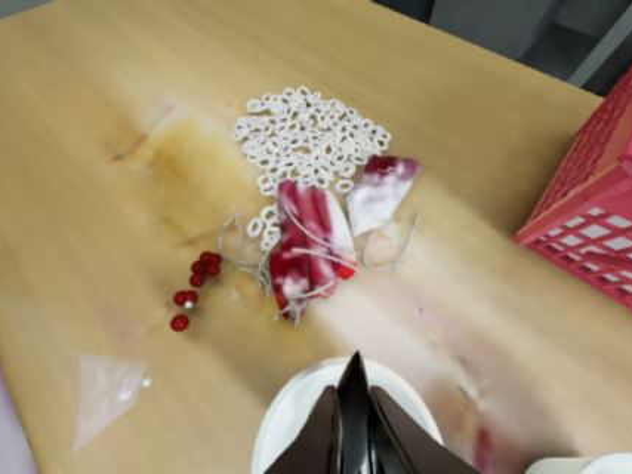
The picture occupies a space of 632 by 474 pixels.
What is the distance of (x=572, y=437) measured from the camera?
149 mm

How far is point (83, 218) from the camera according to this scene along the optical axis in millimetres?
242

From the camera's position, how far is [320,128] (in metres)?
0.283

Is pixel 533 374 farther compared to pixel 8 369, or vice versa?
pixel 8 369

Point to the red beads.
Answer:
(199, 270)

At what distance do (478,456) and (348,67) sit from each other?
40.2 cm

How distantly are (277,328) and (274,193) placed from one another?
4.65 inches

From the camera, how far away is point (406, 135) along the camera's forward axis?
273 millimetres

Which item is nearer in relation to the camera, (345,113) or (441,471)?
(441,471)

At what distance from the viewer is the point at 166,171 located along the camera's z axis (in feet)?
0.864

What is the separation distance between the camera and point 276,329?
0.189 m

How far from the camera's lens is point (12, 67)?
13.99 inches

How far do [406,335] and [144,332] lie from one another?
19.0 cm

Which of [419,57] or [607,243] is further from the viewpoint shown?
[419,57]

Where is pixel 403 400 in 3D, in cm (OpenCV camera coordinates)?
(4.0, 7.4, 11.3)

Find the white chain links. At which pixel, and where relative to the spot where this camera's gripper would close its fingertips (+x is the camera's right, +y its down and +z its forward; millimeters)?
(361,139), offset (38, -157, 183)

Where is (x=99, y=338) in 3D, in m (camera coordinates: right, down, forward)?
(-0.154, 0.073, 0.193)

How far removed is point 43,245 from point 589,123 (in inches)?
20.53

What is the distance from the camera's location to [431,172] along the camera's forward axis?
0.248 meters

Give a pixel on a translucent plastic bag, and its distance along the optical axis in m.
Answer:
[95, 397], 0.169 m
